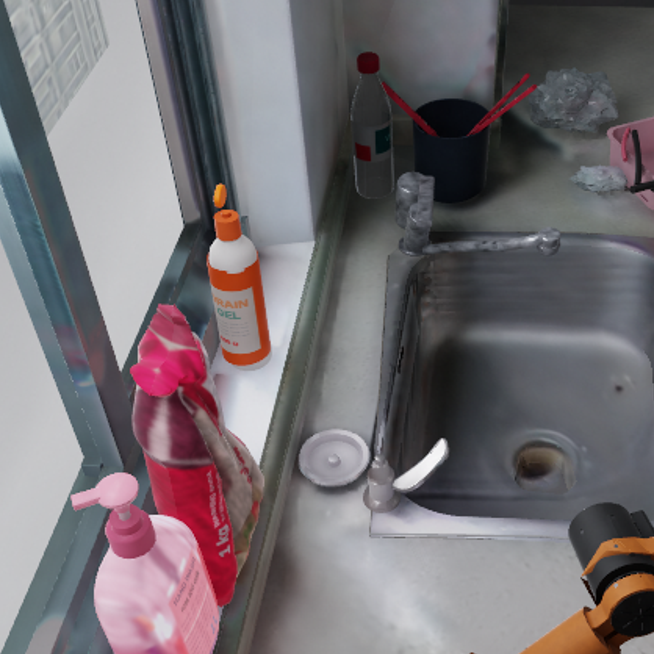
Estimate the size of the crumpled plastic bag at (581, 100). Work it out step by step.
Real size ≈ 14.3 cm
Endpoints: (529, 100), (616, 100)
Apparent size = 616 - 529 = 87 px
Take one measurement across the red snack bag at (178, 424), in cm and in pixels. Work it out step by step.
Real size ≈ 24.4 cm
Endpoints: (140, 341), (242, 564)
Apparent size = sqrt((242 - 140)^2 + (564 - 341)^2) = 245 px
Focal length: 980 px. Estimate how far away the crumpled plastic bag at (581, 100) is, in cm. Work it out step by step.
Depth = focal length * real size / apparent size = 980 * 14.3 / 87 = 161.1 cm
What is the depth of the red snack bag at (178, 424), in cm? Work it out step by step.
Depth = focal length * real size / apparent size = 980 * 24.4 / 245 = 97.6 cm
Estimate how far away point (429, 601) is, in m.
1.035
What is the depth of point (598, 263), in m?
1.464
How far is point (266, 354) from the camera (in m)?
1.212
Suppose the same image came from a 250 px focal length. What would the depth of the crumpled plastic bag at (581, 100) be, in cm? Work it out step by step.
Depth = focal length * real size / apparent size = 250 * 14.3 / 87 = 41.1 cm
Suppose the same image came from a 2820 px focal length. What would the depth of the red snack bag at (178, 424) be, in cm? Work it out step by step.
Depth = focal length * real size / apparent size = 2820 * 24.4 / 245 = 280.8 cm
